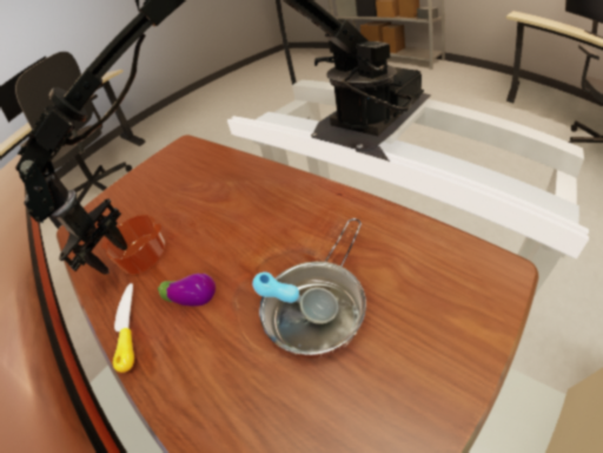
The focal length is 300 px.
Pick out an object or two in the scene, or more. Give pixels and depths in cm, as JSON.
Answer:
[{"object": "purple eggplant", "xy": [196, 294], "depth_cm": 31.6}, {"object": "blue-handled ladle", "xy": [317, 310], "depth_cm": 29.2}, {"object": "yellow-handled knife", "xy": [123, 315], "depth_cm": 32.2}]

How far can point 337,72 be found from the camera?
16.18 inches

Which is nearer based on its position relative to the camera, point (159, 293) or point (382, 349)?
point (382, 349)

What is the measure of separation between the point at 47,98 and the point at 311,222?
6.470 feet

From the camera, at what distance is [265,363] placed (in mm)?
265

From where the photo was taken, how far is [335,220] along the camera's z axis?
38.4 cm

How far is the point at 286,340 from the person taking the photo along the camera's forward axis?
27.8cm

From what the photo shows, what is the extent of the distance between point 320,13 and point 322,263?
303 millimetres

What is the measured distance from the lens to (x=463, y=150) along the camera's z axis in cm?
159.2

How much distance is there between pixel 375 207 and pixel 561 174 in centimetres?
33.9

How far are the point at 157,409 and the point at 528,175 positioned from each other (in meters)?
1.854

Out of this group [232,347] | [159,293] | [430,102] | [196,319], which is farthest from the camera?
[430,102]

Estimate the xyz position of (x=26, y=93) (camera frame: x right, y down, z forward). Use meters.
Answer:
(-1.619, -0.780, 1.143)

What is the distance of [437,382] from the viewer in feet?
0.727

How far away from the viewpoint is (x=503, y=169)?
1.419 metres

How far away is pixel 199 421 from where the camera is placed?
22.9 cm

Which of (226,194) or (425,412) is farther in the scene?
(226,194)

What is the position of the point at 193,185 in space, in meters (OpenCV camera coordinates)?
(-0.187, -0.071, 0.503)
